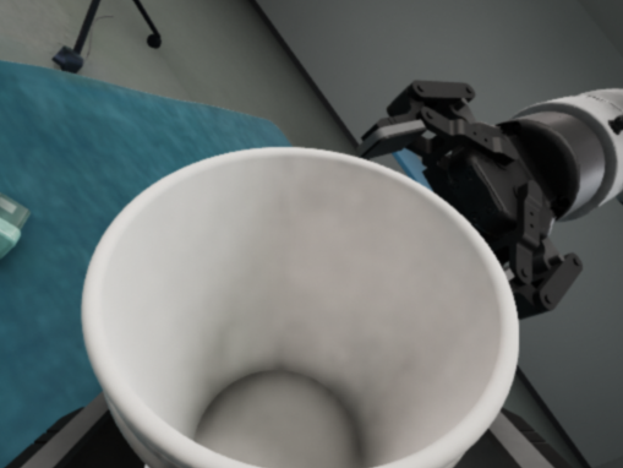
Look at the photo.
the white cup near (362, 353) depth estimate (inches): 5.3
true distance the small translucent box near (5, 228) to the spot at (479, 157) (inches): 10.9
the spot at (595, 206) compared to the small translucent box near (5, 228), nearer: small translucent box near (5, 228)
